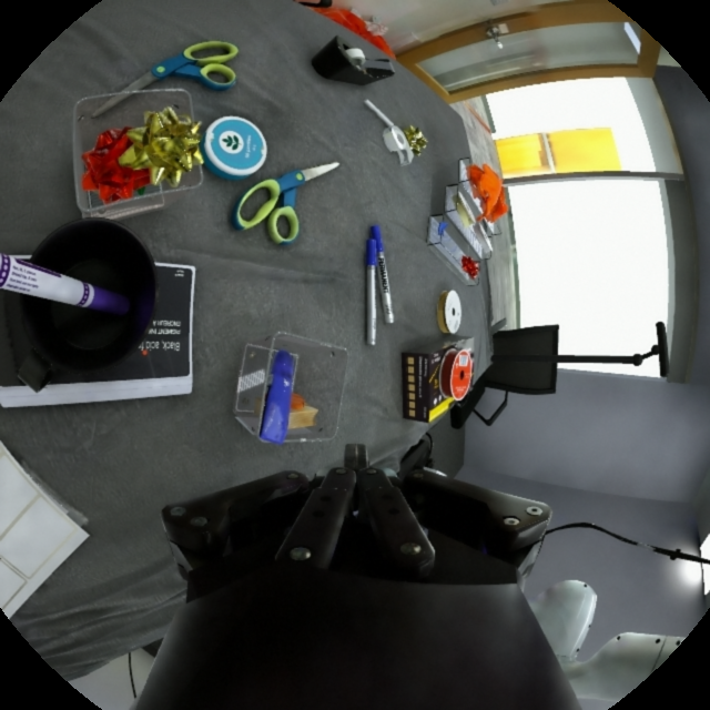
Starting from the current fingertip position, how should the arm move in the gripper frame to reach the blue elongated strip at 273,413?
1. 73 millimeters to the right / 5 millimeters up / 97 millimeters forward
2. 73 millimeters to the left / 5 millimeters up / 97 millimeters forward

2. 73 millimeters to the left / 5 millimeters up / 97 millimeters forward

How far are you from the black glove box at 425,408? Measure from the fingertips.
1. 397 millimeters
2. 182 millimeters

1. 397 millimeters

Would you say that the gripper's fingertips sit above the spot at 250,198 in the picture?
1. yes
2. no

2. no

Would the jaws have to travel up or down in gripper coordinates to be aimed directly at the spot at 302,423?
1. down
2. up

1. down

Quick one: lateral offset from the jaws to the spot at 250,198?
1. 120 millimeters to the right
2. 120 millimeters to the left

2. 120 millimeters to the left

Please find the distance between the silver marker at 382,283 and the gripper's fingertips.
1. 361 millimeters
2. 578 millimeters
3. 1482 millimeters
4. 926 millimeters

1. 361 millimeters

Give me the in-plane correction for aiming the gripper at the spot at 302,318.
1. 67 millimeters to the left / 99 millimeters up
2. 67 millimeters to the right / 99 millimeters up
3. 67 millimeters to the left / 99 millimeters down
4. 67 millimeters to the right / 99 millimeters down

1. 67 millimeters to the left / 99 millimeters up

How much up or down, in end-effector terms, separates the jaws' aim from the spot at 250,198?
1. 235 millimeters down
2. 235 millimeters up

2. 235 millimeters up

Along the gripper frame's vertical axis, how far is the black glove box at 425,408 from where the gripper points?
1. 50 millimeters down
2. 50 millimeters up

1. 50 millimeters down

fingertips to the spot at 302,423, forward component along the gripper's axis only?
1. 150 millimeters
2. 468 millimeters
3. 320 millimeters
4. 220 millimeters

1. 150 millimeters

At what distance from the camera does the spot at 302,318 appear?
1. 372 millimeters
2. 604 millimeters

1. 372 millimeters

